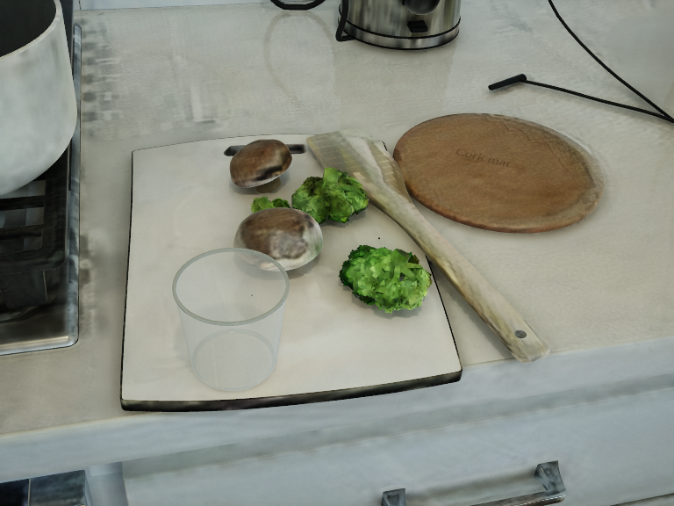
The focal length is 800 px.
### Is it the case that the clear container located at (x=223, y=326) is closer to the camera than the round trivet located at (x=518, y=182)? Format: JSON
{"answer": true}

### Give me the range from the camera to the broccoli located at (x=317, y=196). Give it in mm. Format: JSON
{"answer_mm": 617}

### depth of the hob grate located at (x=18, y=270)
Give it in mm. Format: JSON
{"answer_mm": 519}

